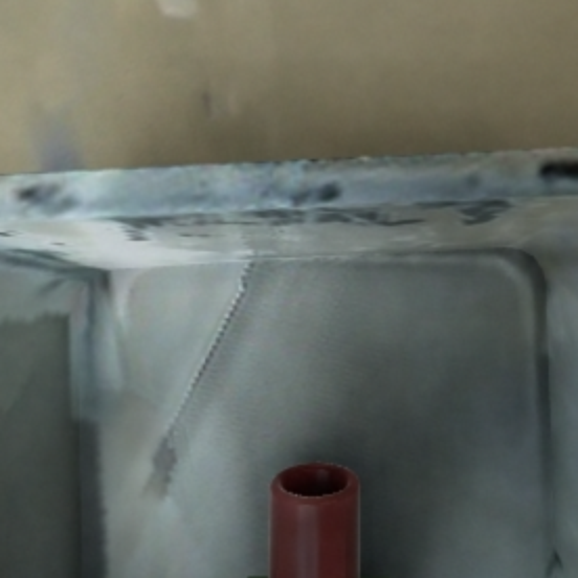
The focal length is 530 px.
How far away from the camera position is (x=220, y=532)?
0.13 metres

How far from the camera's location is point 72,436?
133mm

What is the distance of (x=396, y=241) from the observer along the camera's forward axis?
107 mm

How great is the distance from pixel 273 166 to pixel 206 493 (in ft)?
0.28

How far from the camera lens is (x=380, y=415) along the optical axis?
12.5 centimetres

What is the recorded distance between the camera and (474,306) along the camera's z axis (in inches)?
4.71

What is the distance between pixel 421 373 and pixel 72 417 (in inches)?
3.10

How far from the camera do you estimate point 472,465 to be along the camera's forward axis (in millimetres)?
124

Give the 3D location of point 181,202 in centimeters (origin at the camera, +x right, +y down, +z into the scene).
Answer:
(-1.5, -1.4, 7.8)

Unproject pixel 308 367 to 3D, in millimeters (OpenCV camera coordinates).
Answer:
(6, 16, 126)

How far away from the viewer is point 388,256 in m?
0.12

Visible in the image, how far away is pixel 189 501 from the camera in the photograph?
133 mm

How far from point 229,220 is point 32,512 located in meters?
0.08

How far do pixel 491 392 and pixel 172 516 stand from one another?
0.251 ft

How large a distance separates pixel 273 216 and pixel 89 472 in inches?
3.31

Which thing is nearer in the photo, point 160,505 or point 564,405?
point 564,405

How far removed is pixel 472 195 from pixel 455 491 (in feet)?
0.26

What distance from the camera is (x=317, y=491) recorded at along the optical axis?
119 mm

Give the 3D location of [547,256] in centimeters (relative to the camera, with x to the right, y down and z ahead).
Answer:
(5.8, -0.8, 11.1)
